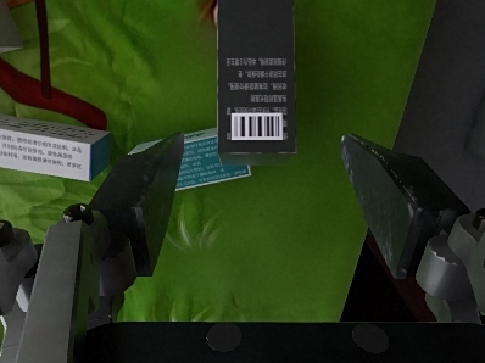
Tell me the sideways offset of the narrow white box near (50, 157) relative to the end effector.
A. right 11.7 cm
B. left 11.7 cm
B
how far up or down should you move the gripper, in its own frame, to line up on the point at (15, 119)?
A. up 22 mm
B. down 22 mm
B
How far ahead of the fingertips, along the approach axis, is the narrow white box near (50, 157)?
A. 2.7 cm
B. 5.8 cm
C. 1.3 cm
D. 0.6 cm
B
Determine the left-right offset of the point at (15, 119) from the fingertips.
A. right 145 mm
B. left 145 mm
B
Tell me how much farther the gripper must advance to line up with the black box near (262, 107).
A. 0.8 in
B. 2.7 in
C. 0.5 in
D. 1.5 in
D
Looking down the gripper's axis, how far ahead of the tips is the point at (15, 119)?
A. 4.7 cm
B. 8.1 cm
B
